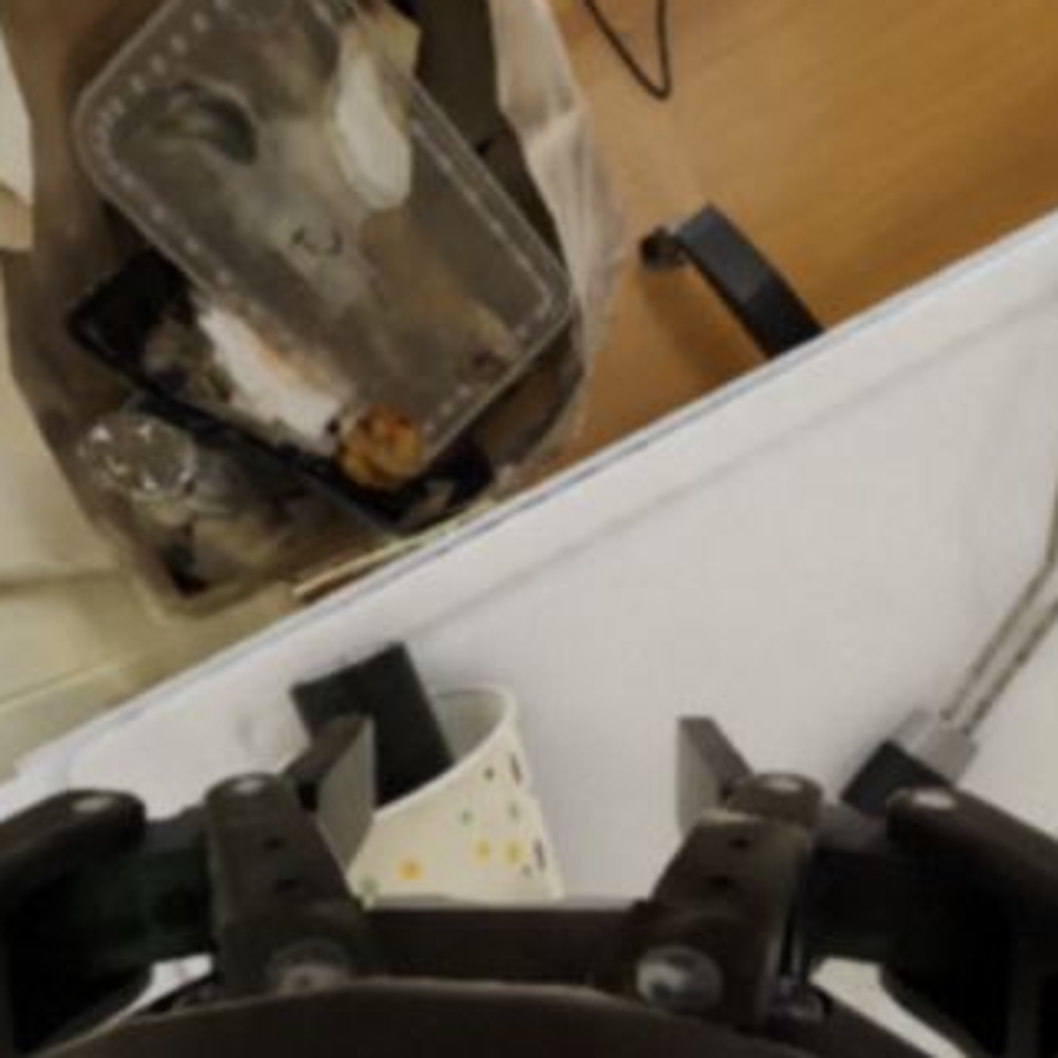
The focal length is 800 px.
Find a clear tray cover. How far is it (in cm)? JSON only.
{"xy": [312, 312], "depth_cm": 45.5}
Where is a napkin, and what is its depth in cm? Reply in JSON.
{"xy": [236, 375], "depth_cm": 43.2}
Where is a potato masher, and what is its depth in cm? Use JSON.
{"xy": [950, 748], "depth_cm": 25.5}
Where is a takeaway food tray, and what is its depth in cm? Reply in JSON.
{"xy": [104, 309], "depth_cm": 39.9}
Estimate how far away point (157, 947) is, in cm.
10.2
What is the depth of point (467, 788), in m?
0.198
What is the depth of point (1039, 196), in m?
1.282
